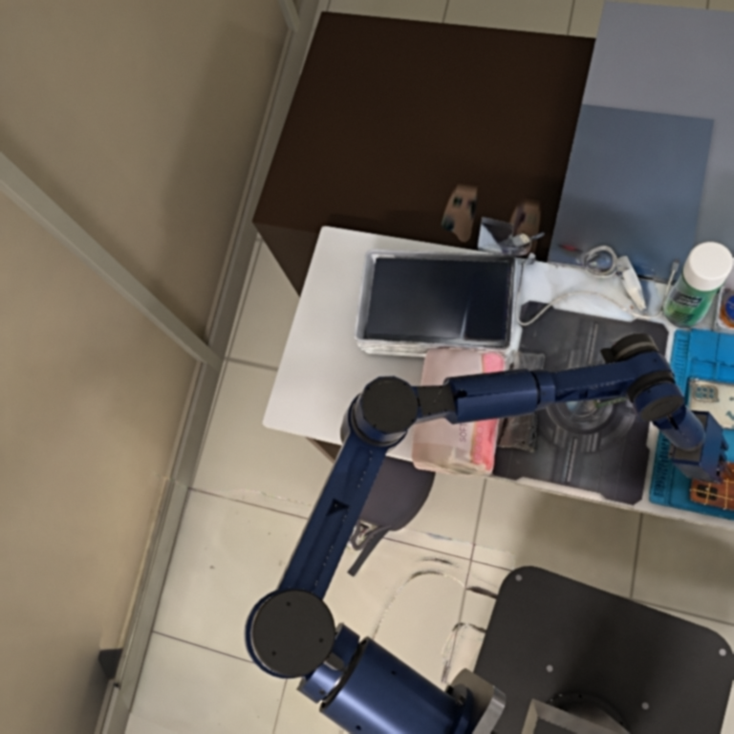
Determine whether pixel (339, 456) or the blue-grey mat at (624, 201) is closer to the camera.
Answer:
pixel (339, 456)
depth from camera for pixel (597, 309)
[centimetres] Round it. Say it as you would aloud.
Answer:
one hundred forty-three centimetres
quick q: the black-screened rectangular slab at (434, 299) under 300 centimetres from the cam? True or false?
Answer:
true
